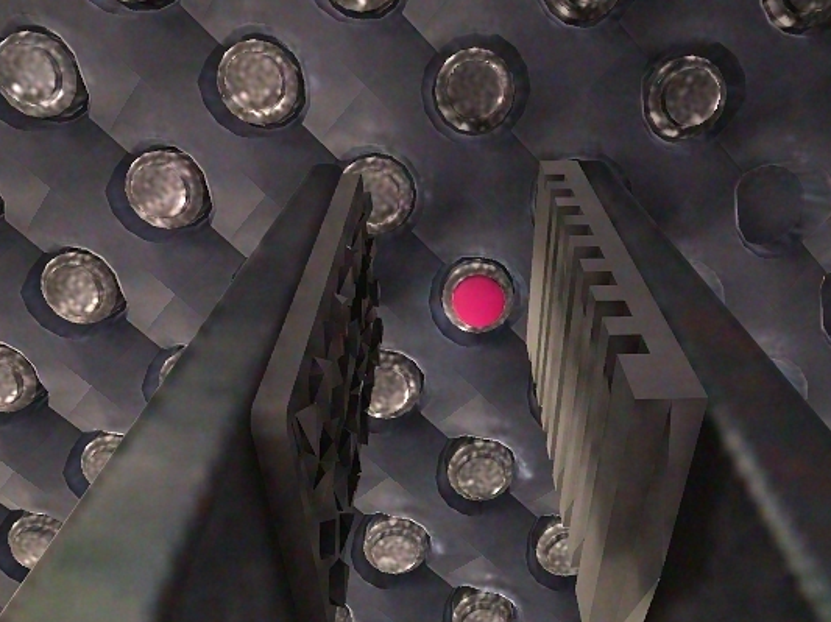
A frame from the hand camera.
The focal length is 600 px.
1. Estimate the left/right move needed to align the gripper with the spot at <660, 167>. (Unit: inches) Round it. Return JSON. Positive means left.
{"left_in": -1}
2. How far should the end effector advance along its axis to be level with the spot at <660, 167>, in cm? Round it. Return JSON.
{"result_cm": 1}
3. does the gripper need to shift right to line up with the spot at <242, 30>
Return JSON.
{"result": false}
